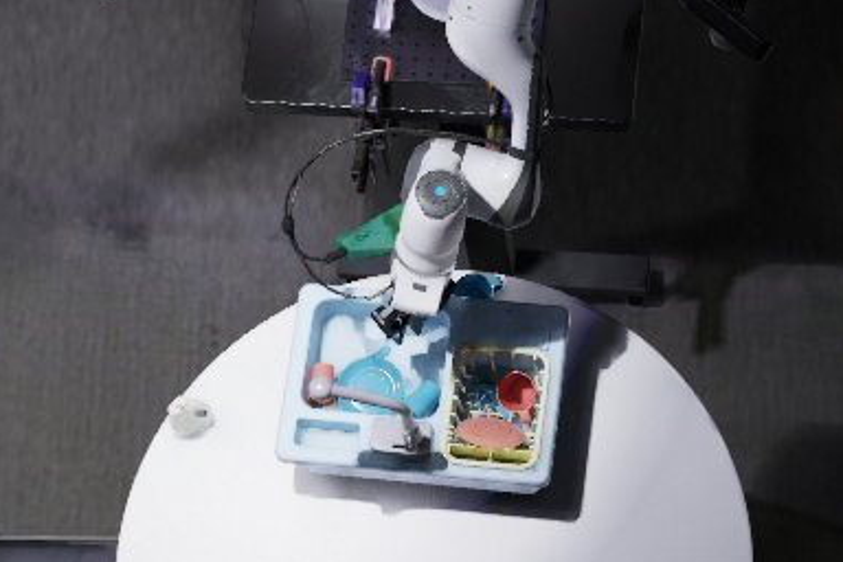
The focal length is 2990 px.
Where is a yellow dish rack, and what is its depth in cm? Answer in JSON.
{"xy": [514, 464], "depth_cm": 417.2}
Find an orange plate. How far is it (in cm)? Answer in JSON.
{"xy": [473, 429], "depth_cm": 420.7}
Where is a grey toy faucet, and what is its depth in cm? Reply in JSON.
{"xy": [405, 437], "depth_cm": 415.9}
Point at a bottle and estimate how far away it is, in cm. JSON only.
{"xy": [200, 416], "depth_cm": 431.6}
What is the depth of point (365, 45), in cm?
458.2
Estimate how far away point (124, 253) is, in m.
5.63
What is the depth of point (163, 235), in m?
5.63
